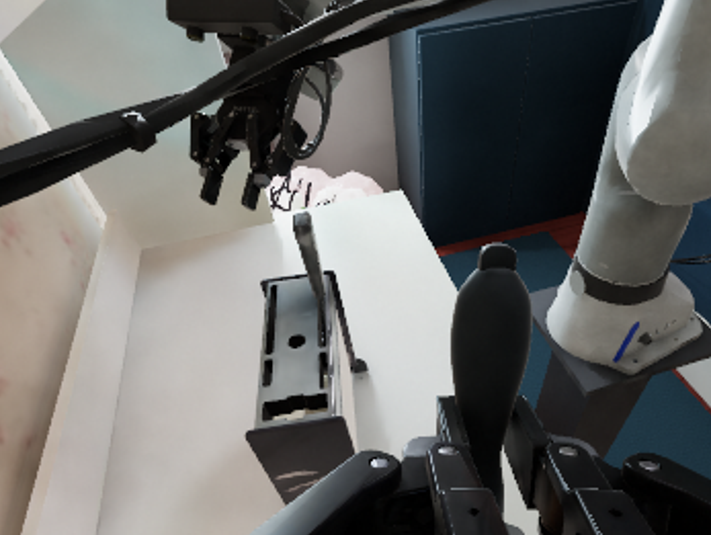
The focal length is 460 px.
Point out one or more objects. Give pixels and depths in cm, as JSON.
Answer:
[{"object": "knife block", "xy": [294, 353], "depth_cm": 45.9}, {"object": "sharpening steel", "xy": [480, 314], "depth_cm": 13.3}]

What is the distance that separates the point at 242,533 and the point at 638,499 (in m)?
0.540

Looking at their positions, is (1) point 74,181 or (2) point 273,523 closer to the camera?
(2) point 273,523

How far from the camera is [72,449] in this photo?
0.566 m

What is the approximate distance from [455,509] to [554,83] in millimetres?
1885

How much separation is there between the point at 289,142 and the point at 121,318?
1.813ft

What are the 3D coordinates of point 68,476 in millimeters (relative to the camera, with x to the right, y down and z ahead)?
(-327, 245, 543)

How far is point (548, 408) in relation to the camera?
84.4 cm

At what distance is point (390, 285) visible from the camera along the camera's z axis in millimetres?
817

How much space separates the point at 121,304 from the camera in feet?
2.711

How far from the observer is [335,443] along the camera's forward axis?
0.416 meters

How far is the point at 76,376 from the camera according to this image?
62.5 centimetres

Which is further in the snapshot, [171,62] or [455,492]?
[171,62]

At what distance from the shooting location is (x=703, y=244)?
3.946 ft

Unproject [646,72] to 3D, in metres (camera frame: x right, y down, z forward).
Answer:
(0.257, -0.169, 0.393)

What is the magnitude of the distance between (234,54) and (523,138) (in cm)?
151.1

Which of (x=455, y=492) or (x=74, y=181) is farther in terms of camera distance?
(x=74, y=181)

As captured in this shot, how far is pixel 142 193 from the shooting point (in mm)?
925
